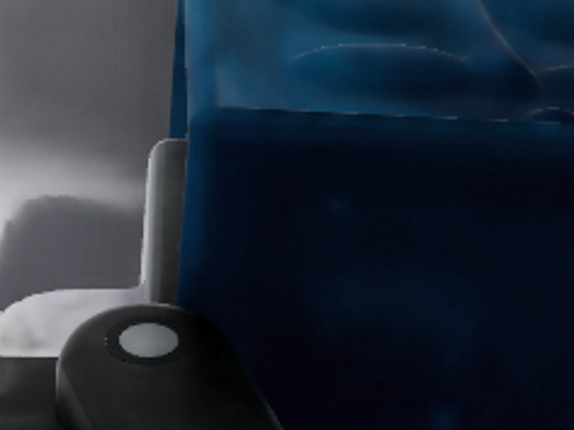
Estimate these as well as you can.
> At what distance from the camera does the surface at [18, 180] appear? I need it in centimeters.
20.2 cm
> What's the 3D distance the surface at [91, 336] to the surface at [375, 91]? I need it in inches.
1.2 in
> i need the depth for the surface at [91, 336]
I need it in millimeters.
122 mm
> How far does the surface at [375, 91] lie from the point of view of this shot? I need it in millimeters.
136 mm
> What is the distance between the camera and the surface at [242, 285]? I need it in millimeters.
127 mm
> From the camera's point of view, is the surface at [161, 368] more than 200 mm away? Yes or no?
No
